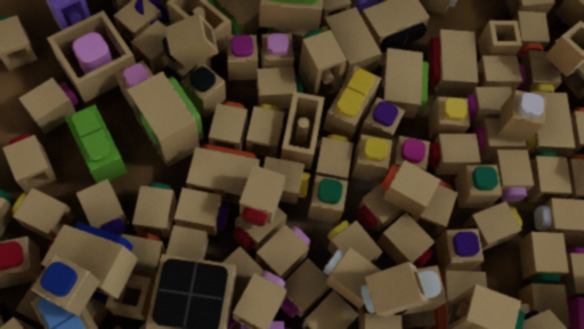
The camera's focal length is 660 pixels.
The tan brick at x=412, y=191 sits 15.0 cm from the camera.
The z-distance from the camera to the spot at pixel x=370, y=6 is 18.4 cm.
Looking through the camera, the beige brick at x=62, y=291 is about 12.1 cm away.
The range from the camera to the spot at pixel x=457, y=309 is 14.6 cm.
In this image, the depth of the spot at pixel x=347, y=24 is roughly 17.6 cm.
